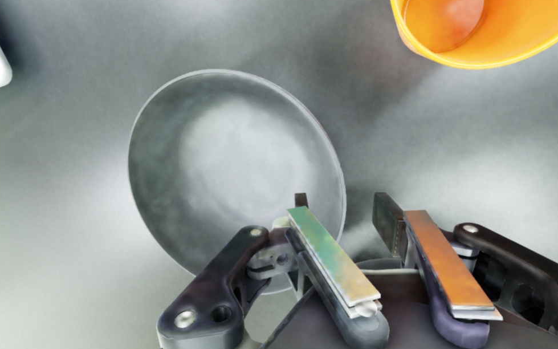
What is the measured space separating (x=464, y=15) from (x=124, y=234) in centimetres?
38.7

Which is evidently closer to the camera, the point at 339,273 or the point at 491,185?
the point at 339,273

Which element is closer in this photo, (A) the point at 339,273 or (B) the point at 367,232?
(A) the point at 339,273

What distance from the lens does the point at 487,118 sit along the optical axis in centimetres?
18.6

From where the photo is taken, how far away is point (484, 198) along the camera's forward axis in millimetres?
202

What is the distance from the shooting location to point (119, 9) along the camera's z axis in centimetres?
23.9

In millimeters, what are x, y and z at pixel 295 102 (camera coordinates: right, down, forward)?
(10, -42, 157)

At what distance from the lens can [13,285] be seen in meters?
0.440

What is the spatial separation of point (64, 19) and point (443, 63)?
0.326 metres

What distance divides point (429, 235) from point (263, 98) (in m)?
0.154

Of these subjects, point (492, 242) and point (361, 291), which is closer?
point (361, 291)

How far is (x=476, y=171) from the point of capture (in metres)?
0.198

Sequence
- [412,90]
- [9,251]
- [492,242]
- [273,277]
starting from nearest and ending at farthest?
[492,242]
[412,90]
[273,277]
[9,251]

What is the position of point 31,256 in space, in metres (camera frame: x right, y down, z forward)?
(-0.363, 0.120, 0.399)

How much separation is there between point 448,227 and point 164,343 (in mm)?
223

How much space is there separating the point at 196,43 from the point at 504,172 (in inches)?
10.30

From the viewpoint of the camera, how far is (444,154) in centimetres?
20.1

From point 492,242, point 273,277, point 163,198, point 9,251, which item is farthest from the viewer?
point 9,251

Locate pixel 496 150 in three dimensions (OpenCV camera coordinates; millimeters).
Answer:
(156, -17, 190)

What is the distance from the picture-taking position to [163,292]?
1.120ft

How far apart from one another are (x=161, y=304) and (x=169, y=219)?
0.174 meters

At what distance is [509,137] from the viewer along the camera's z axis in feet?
0.609

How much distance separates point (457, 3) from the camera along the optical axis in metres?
0.168
